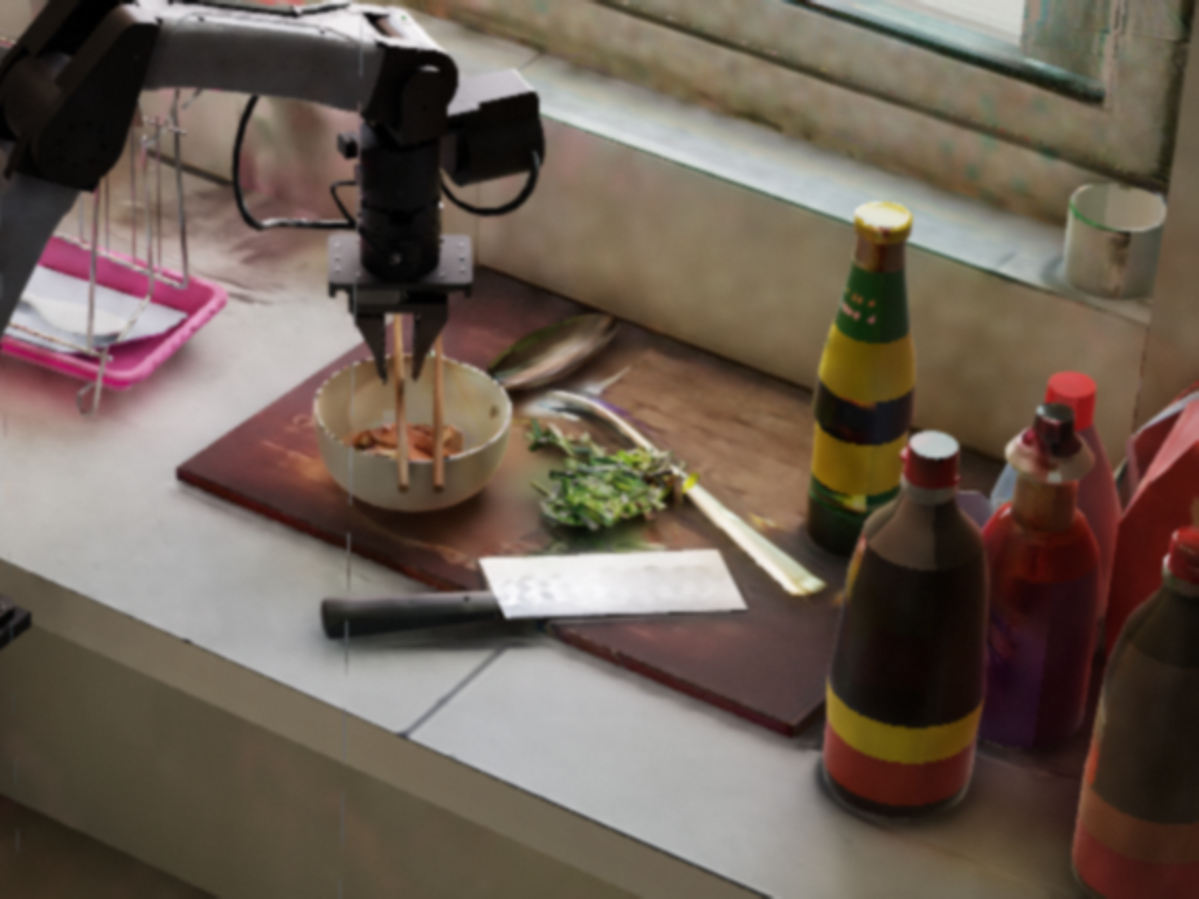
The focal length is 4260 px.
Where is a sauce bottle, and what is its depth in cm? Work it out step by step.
Location: (873, 752)
Opposite edges: (839, 619), (986, 630)
Size in pixels = √((986 − 839)² + (630 − 619)²) = 147 px
Physical size ≈ 9.5 cm
Distance from the camera = focal length × physical size ÷ size in pixels = 4260 × 9.5 ÷ 147 = 275.3 cm
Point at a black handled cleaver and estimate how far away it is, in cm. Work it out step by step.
Location: (567, 592)
Opposite edges: (320, 604), (730, 577)
Size in pixels = √((730 − 320)² + (604 − 577)²) = 411 px
Physical size ≈ 29.2 cm
Distance from the camera = focal length × physical size ÷ size in pixels = 4260 × 29.2 ÷ 411 = 302.7 cm
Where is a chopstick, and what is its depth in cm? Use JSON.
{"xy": [398, 402], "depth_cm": 304.6}
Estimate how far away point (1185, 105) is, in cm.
290.3
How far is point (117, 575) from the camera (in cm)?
300.4
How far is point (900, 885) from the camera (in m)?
2.742
